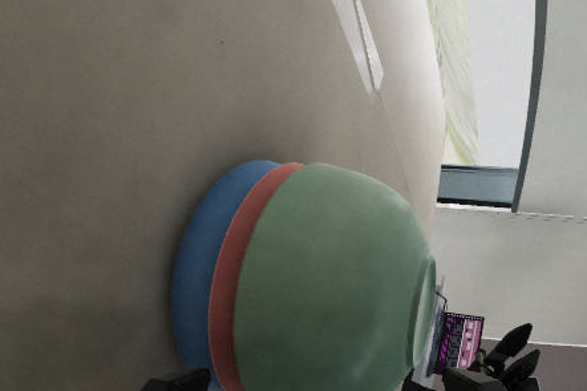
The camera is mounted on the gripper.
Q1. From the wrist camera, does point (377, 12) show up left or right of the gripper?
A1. right

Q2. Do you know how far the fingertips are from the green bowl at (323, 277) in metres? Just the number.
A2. 0.038

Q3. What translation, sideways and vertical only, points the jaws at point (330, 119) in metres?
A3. 0.003 right, 0.106 up

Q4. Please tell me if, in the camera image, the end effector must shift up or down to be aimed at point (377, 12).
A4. up

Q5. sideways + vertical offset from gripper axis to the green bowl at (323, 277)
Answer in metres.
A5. 0.002 right, 0.035 up

